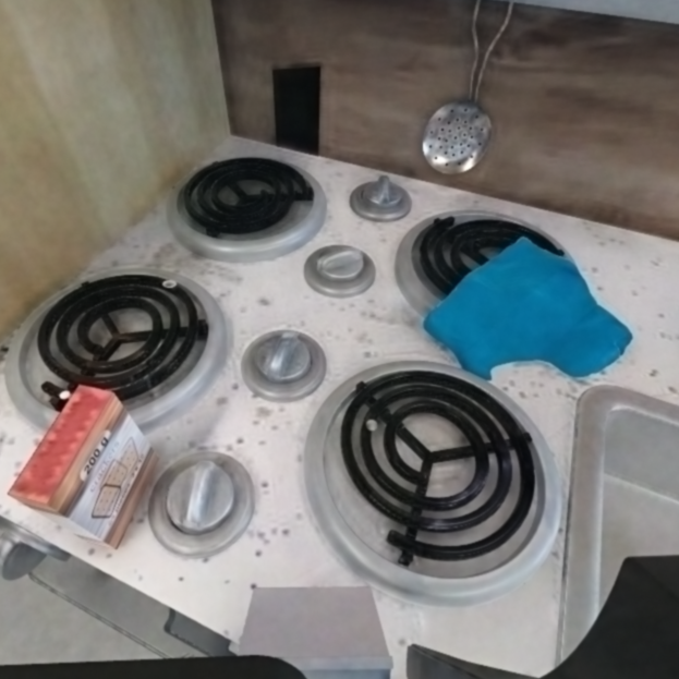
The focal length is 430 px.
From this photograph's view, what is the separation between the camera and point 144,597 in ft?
0.976

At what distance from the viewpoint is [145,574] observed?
0.195 m

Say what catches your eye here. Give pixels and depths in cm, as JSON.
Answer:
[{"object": "stove knob", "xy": [205, 488], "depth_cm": 20.4}, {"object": "slotted skimmer", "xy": [447, 116], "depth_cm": 35.6}, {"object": "blue cloth", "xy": [508, 299], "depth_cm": 28.2}, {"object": "panel knob", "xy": [7, 556], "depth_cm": 22.9}]

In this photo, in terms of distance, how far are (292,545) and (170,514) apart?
0.202 ft

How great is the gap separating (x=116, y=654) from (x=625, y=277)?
2.762 feet

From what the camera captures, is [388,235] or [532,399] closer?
[532,399]

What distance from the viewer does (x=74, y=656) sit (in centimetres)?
63.6

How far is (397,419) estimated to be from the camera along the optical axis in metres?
0.234

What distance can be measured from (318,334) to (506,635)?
191 millimetres

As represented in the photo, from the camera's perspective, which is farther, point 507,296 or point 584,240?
point 584,240

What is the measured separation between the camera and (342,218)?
37.4cm

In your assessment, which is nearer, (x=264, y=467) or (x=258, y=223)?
(x=264, y=467)

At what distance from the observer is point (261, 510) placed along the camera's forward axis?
217mm

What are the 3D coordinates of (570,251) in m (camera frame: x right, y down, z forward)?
(0.182, -0.069, 0.361)

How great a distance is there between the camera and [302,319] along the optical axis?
0.985 feet

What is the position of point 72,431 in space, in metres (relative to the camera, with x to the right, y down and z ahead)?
(-0.106, 0.036, 0.164)

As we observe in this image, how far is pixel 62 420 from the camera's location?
0.548 feet

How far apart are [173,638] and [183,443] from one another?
15.7 centimetres
